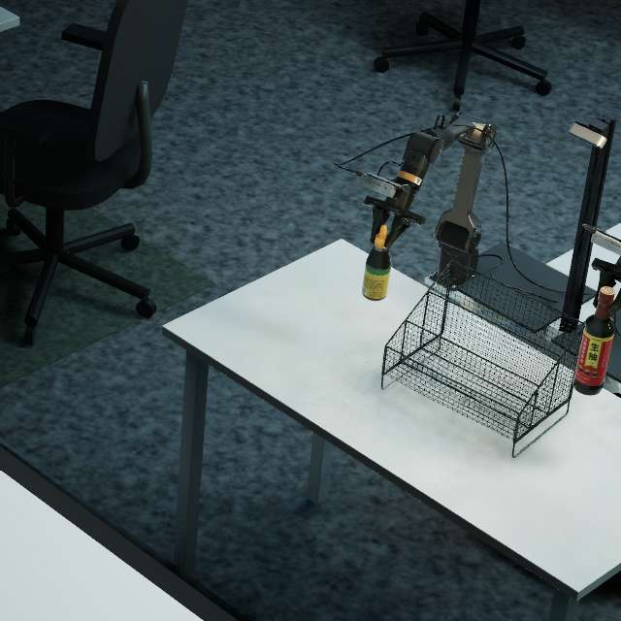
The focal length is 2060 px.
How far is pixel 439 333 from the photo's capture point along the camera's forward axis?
466.8 cm

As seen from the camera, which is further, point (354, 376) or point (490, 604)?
point (490, 604)

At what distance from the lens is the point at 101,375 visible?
5788mm

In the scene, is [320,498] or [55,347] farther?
[55,347]

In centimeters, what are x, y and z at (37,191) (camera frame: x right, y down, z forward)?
(-75.1, -32.7, 567.7)

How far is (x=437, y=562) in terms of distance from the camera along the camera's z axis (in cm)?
523.5

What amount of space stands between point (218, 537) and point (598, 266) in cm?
147.4

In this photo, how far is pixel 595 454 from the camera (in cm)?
441.5

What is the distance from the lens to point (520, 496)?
4.274 m

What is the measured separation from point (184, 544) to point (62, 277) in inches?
55.71

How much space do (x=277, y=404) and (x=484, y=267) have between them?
74.8 centimetres

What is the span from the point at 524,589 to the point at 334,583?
47.9 cm

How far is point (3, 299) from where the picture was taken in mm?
6055

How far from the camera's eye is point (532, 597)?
16.907 feet

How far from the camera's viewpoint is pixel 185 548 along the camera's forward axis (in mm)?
5018

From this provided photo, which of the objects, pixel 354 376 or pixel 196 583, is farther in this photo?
pixel 196 583

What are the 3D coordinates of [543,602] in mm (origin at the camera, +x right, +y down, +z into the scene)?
(581, 726, 5142)
